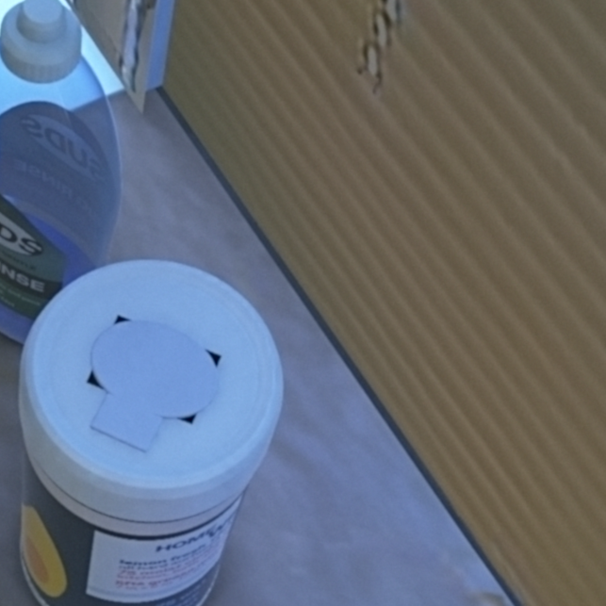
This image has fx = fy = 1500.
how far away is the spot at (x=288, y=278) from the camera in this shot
about 0.876 m
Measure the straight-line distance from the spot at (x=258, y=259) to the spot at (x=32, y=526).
about 0.252 m
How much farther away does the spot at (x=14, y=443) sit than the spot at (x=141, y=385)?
about 0.198 m
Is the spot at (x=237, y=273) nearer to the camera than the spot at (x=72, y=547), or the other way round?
the spot at (x=72, y=547)
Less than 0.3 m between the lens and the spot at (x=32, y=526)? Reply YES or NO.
NO
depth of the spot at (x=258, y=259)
about 0.870 m
